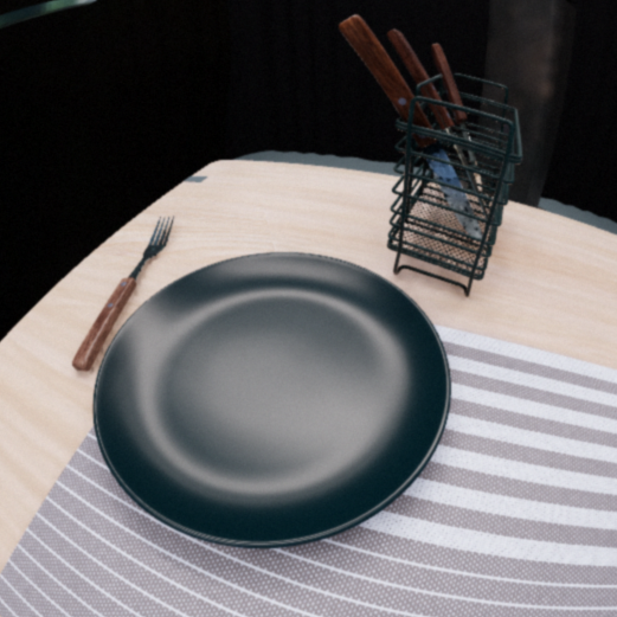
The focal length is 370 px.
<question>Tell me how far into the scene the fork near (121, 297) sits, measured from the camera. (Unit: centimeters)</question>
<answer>27.7 cm</answer>
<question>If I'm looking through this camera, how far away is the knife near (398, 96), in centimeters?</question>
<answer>19.9 cm</answer>
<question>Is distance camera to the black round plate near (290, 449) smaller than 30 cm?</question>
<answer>Yes</answer>
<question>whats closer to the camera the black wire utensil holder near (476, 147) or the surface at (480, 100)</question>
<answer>The black wire utensil holder near (476, 147)</answer>
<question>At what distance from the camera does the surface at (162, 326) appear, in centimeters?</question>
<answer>24.2 cm</answer>
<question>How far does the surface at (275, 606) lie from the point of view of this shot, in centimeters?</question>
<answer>12.6 cm</answer>
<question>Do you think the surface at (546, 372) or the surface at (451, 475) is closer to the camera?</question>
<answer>The surface at (451, 475)</answer>
